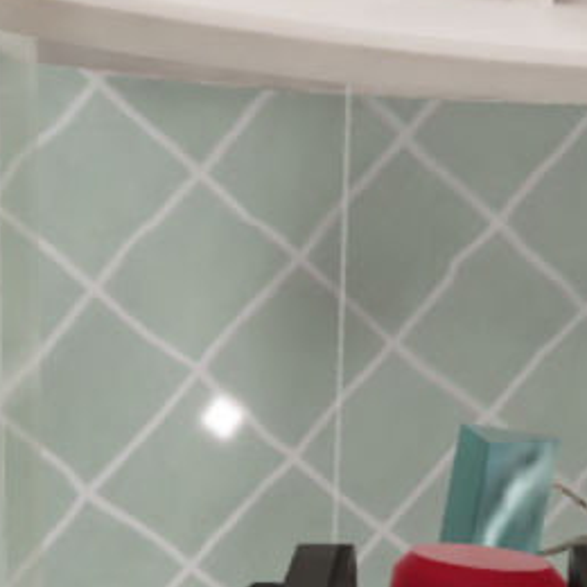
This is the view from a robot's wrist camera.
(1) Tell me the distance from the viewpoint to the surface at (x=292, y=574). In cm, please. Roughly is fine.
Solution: around 14 centimetres
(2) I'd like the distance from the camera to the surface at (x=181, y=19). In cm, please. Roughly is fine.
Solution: around 17 centimetres
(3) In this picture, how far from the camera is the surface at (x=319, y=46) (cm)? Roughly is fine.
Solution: around 17 centimetres
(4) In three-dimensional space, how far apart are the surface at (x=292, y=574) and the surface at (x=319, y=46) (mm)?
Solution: around 73 millimetres
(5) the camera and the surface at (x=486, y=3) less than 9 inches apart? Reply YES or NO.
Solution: YES
